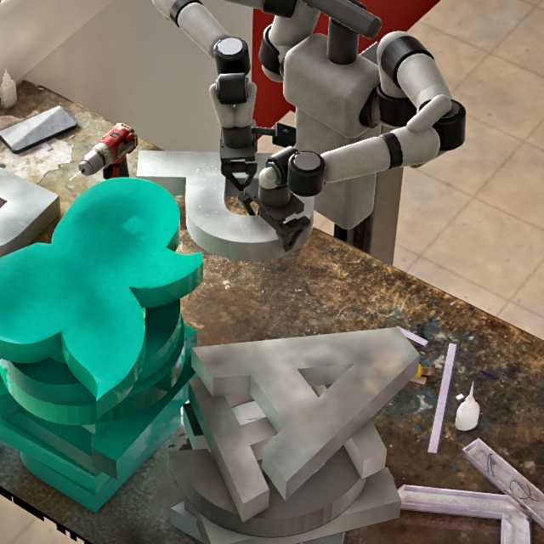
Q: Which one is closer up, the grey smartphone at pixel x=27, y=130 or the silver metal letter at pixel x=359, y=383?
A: the silver metal letter
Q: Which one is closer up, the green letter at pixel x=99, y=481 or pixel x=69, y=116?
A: the green letter at pixel x=99, y=481
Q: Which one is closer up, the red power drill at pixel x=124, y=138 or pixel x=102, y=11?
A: the red power drill at pixel x=124, y=138
